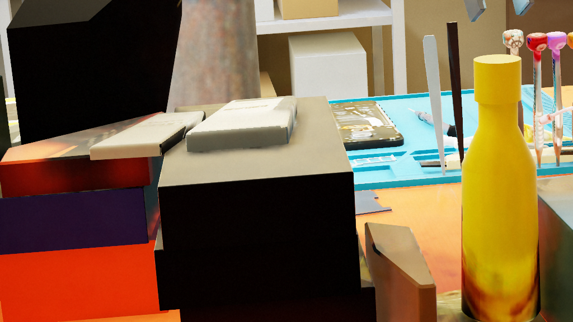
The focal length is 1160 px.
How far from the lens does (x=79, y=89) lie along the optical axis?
2.475 ft

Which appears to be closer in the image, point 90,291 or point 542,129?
point 90,291

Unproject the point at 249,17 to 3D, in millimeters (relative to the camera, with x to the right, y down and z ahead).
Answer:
(-45, -173, 1387)

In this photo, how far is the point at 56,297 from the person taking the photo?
712mm

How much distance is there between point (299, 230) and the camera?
24.77 inches

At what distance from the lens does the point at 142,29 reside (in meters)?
0.777

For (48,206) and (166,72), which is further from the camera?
(166,72)

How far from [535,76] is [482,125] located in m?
0.287

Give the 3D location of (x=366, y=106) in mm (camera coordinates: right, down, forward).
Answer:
(81, -55, 1172)

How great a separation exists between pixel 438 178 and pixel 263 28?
2078mm

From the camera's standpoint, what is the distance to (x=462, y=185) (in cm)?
65.8

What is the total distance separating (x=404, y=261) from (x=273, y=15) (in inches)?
94.89

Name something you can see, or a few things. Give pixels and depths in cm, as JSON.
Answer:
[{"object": "black box", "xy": [249, 275], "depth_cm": 63.7}, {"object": "yellow bottle", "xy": [496, 142], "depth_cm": 63.9}, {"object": "small pack", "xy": [251, 129], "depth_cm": 68.2}]

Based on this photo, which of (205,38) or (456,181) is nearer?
(456,181)

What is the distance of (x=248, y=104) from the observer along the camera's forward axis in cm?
74.1

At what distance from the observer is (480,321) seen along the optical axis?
667mm

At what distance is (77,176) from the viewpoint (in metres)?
0.691

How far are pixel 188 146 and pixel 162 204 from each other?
0.230 ft
